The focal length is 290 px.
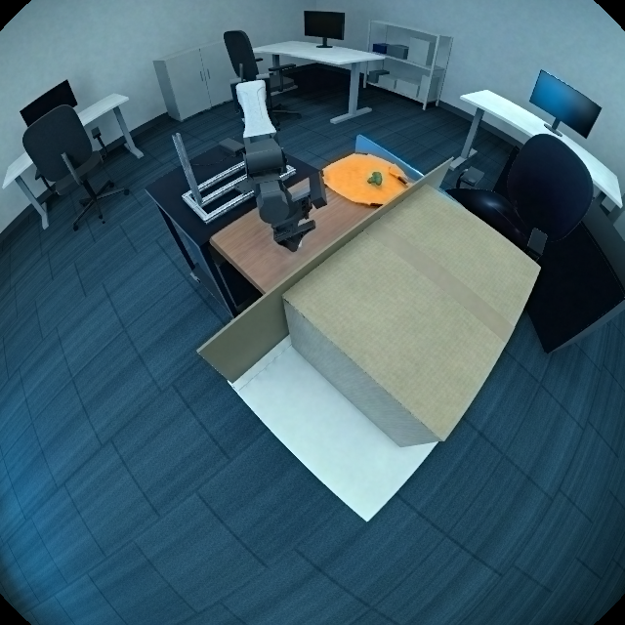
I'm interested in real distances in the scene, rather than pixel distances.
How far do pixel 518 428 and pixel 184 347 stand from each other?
73.29 inches

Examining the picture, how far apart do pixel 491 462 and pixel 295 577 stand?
1088 millimetres

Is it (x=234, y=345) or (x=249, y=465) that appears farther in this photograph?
(x=249, y=465)

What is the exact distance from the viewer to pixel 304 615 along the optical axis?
79.8 centimetres

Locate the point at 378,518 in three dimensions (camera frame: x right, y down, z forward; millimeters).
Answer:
(294, 917, 1044)

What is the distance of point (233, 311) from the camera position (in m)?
1.304

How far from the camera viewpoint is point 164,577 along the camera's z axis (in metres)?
0.853

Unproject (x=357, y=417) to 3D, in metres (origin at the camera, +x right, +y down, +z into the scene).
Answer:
(0.106, 0.246, 0.642)

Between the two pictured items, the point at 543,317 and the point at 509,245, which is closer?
the point at 509,245

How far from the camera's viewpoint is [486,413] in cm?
124.9

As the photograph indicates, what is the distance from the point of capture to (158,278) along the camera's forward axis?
1.664 m

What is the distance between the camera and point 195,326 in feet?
4.934

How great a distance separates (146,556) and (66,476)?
0.668m

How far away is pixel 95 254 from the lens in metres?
1.802

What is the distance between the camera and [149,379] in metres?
1.355

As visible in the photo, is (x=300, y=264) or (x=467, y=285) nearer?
(x=467, y=285)

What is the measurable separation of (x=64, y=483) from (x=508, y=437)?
97.66 inches
